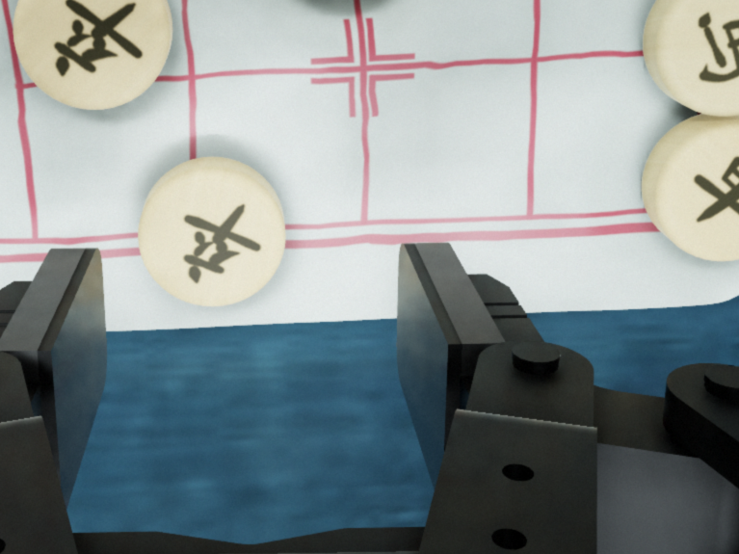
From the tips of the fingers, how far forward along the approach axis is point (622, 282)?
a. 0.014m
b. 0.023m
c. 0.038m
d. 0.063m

c

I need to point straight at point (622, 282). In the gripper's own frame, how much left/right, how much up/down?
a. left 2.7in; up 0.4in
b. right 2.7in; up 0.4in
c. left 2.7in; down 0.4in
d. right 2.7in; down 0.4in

d

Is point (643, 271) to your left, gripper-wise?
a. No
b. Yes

a

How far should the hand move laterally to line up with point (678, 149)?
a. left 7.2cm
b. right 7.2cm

b

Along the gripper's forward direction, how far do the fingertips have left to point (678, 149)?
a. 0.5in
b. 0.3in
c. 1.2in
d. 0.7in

c

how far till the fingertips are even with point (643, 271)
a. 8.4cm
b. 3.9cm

b

